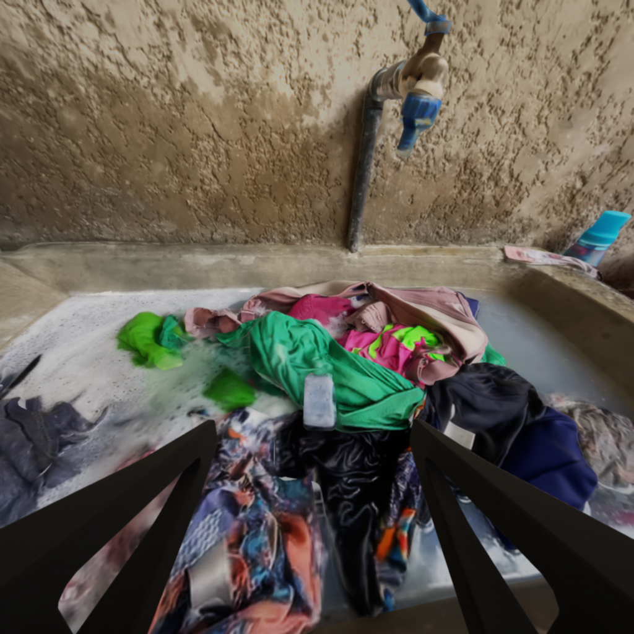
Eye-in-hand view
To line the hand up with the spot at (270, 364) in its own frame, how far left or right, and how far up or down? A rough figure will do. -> left by 6 cm / down by 6 cm
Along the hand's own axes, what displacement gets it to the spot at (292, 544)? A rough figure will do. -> left by 2 cm / down by 16 cm / forward by 4 cm
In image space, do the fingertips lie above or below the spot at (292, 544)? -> above
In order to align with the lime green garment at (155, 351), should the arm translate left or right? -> left
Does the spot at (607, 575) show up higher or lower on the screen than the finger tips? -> lower
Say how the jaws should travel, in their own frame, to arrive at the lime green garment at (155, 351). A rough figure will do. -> left by 24 cm / down by 7 cm / forward by 22 cm
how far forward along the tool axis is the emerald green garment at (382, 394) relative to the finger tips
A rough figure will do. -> approx. 13 cm
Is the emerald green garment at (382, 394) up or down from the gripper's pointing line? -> down
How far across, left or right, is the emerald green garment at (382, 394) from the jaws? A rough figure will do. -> right by 7 cm
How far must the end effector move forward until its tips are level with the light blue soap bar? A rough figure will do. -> approx. 13 cm
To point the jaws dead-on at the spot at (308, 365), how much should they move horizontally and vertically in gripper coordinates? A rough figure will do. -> left by 1 cm / down by 6 cm
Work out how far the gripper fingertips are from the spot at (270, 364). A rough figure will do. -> approx. 18 cm
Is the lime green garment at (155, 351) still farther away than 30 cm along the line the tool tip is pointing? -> no
